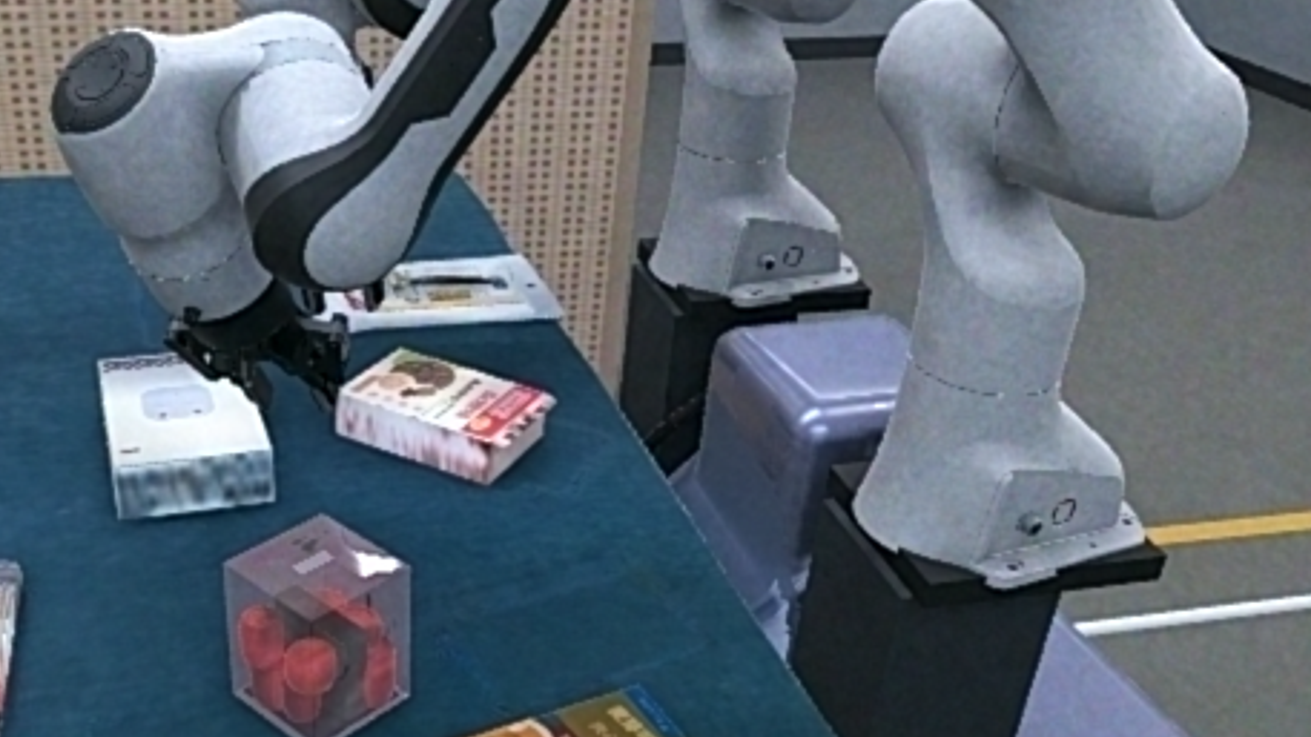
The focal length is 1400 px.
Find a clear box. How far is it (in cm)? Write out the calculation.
Position in the image: (345, 640)
Edge pixels: (229, 633), (410, 633)
Apparent span = 410 - 229 = 181 px
Physical span ≈ 11.4 cm
Depth = focal length · physical span / apparent span = 1400 · 11.4 / 181 = 88.2 cm
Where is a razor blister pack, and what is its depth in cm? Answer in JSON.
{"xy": [460, 282], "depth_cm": 145.5}
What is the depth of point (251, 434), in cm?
110.6
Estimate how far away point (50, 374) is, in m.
1.275
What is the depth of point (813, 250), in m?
1.471
